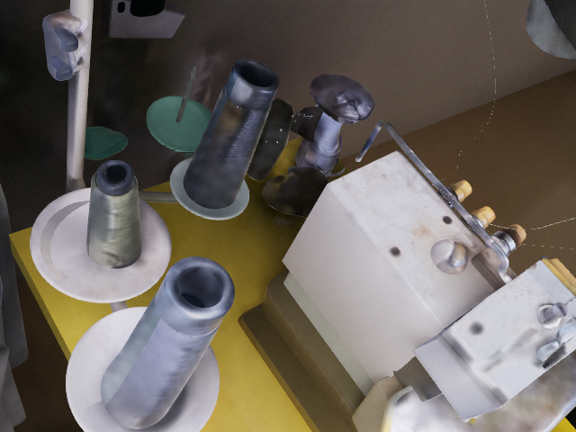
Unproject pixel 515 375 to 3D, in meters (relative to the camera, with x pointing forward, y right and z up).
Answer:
(0.407, 0.171, -0.120)

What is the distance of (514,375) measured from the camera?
40.7cm

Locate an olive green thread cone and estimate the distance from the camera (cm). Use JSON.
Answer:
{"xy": [112, 186], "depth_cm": 42.0}

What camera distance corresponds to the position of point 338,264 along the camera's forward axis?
52.6 cm

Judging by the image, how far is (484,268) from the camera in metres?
0.470

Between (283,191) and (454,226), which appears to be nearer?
(454,226)

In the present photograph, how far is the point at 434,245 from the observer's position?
47.8 centimetres

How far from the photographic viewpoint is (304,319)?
2.038ft

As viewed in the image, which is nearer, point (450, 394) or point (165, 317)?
point (165, 317)

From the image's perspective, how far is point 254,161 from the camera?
78.7 cm

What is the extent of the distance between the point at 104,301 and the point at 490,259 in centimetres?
34.2

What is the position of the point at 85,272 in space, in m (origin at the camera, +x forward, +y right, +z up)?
(0.491, -0.184, -0.051)

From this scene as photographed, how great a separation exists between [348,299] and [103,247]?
0.236m

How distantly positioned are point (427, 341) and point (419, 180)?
15.7 centimetres

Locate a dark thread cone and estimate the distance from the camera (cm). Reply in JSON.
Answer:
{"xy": [222, 160], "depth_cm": 54.5}

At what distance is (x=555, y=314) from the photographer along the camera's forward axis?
1.299 feet

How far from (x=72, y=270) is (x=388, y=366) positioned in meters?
0.309

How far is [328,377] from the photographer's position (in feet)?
1.929

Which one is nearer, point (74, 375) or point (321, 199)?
point (74, 375)

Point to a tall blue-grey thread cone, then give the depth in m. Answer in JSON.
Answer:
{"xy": [131, 388], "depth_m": 0.386}
